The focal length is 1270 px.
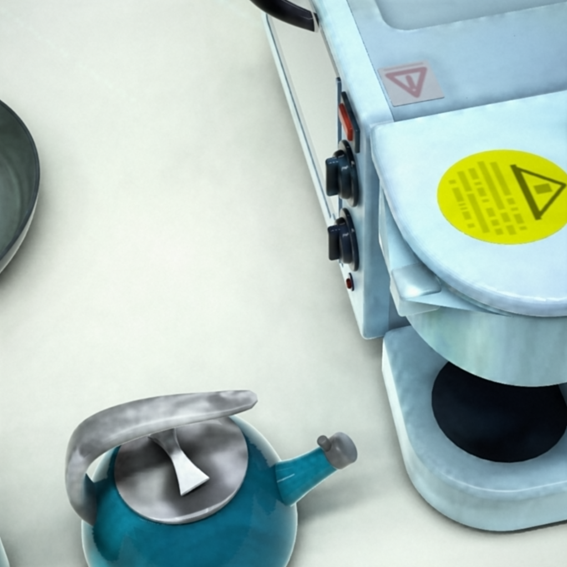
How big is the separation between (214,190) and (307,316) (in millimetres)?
133

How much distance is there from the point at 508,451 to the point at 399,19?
0.809ft

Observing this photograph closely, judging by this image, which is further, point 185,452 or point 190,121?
point 190,121

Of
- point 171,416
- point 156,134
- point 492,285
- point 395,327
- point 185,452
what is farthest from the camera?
point 156,134

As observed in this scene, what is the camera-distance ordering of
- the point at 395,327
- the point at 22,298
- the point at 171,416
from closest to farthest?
the point at 171,416 < the point at 395,327 < the point at 22,298

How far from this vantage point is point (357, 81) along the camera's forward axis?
0.656m

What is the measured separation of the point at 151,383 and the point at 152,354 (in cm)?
2.3

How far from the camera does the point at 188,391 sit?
782 millimetres

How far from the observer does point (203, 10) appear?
1025 millimetres

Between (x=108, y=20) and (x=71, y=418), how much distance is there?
38.6cm

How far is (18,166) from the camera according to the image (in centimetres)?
89.7

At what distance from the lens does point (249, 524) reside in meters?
0.653

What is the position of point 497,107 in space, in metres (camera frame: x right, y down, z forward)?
(0.106, -0.088, 0.630)

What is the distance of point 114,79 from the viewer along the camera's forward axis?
0.975 m

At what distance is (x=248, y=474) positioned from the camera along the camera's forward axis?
65.8 centimetres

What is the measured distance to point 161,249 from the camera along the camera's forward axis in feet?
2.818

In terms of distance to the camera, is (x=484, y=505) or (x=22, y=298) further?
(x=22, y=298)

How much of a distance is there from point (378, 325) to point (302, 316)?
7.7cm

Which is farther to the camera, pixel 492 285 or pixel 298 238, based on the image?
pixel 298 238

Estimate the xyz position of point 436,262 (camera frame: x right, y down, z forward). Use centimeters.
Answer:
(6.9, -0.9, 57.2)

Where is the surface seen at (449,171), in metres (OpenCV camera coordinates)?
(0.079, -0.054, 0.604)

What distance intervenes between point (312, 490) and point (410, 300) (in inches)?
7.74

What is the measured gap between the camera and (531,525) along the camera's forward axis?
2.309 ft
